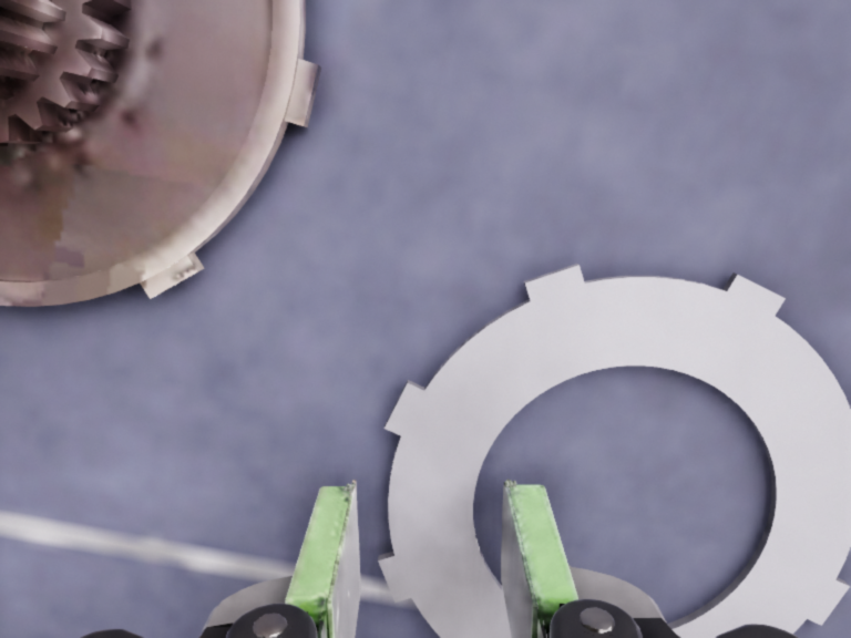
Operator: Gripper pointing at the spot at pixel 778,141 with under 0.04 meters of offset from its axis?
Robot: no
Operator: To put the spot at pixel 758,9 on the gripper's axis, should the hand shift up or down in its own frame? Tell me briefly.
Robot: Move up.
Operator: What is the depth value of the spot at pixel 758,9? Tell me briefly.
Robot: It's about 0.119 meters away.
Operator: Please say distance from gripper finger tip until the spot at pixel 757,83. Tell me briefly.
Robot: Around 0.106 meters, I'd say.
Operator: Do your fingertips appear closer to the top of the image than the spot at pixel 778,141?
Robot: No.
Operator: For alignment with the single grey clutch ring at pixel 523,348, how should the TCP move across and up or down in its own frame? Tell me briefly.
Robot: It's 0.019 meters right and 0.037 meters up.
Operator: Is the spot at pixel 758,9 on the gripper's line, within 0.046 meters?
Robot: no
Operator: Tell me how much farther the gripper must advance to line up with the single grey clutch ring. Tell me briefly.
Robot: About 0.007 meters.
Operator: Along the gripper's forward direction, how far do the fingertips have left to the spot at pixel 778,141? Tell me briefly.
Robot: 0.010 meters ahead.
